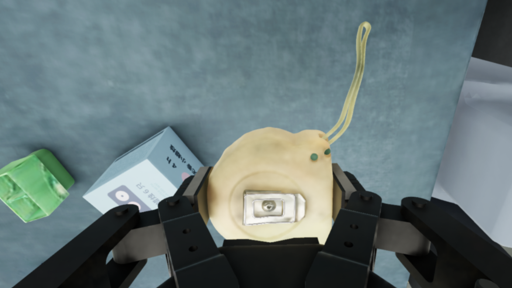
To reach the green block, how far do I go left or right, up or down, forward or back? left by 10.0 inches, down by 2.1 inches, forward by 4.3 inches
